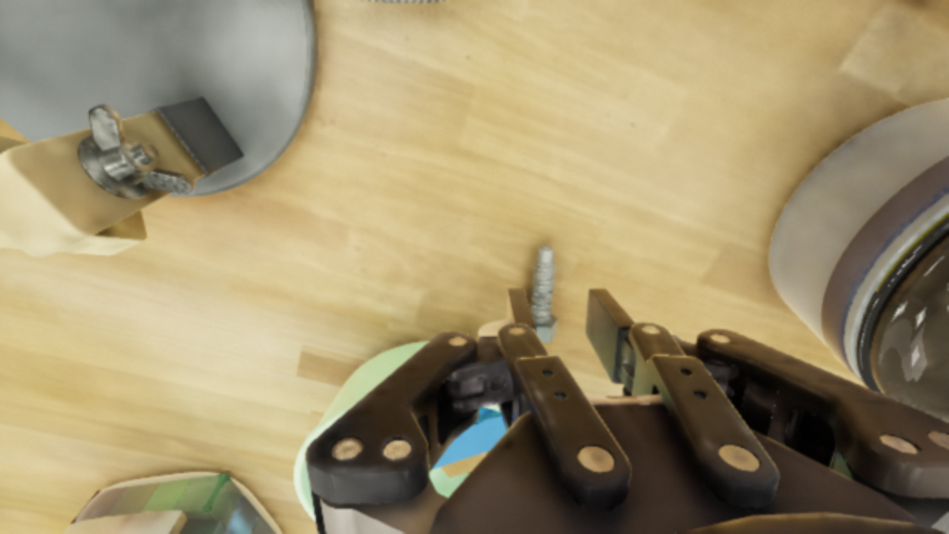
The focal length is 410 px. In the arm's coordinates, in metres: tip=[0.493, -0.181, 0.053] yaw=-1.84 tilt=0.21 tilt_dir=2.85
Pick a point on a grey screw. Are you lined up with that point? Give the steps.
Grey screw: at (540, 276)
Going straight down, the gripper lands at: (542, 266)
Error right in the picture ~ -0.002 m
Error up in the picture ~ -0.005 m
Picture right, in the arm's axes = (cos(yaw), sin(yaw)) = (cos(-1.84), sin(-1.84)) = (-0.266, -0.964)
Picture up, in the arm's axes = (-sin(yaw), cos(yaw)) = (0.964, -0.266)
Move = error right * picture right + error up * picture up = -0.002 * (-0.266, -0.964) + (-0.005) * (0.964, -0.266) = (-0.004, 0.003) m
Target = tip + move = (0.493, -0.181) + (-0.004, 0.003) = (0.489, -0.178) m
Distance to move = sqrt((-0.004)**2 + 0.003**2) = 0.005 m
Lined up (within 0.02 m)? 0.005 < 0.02, so yes
